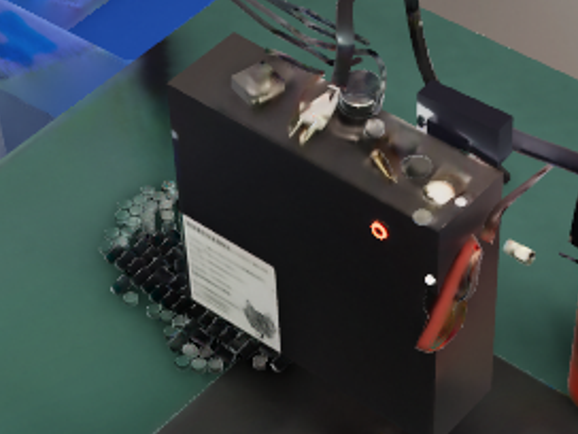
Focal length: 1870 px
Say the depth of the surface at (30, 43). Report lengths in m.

Roughly 2.33 m

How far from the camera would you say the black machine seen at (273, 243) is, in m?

Roughly 1.51 m

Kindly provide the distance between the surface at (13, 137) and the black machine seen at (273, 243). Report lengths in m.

Roughly 1.06 m

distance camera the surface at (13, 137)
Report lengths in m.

Roughly 2.50 m

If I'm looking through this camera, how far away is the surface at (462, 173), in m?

Roughly 1.39 m

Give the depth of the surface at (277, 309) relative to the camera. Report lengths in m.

Roughly 1.56 m

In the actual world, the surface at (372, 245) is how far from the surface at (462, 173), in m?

Roughly 0.09 m

